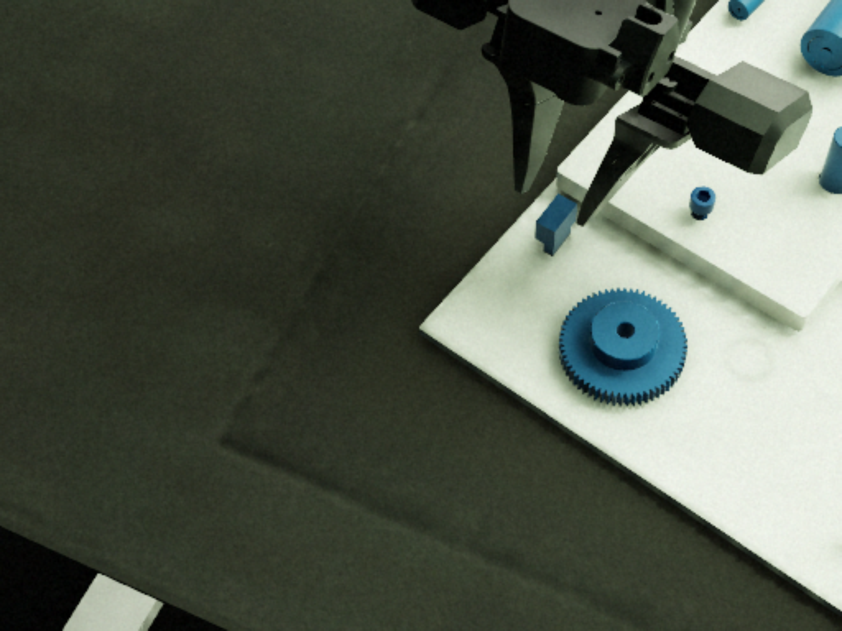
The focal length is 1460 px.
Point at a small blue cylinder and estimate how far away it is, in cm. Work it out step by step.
Position in the image: (701, 202)
Endpoints: (697, 220), (705, 187)
Span in the image = sqrt((705 - 697)^2 + (220 - 187)^2) = 34 px
Physical span: about 1.8 cm
Distance = focal length * physical span / span in the image = 1460 * 1.8 / 34 = 77.3 cm
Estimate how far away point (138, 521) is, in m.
0.691
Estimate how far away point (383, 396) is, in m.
0.721
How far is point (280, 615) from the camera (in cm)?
66.4
